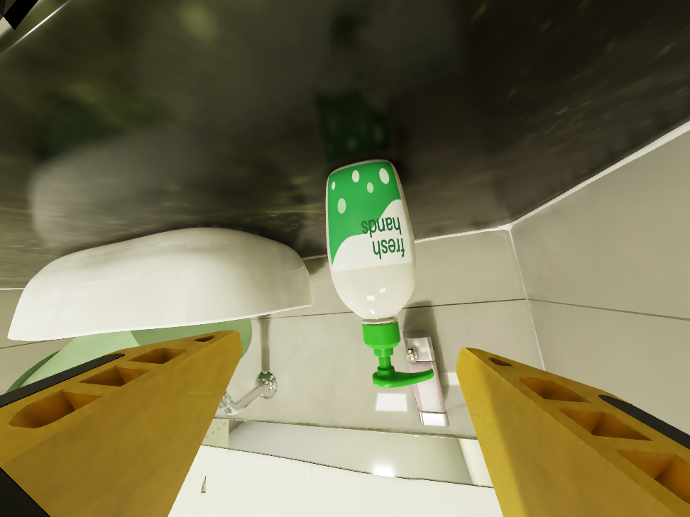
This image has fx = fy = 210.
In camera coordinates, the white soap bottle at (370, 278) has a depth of 6.1 inches.
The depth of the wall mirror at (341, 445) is 20.3 inches.
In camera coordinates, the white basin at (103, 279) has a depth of 9.5 inches.
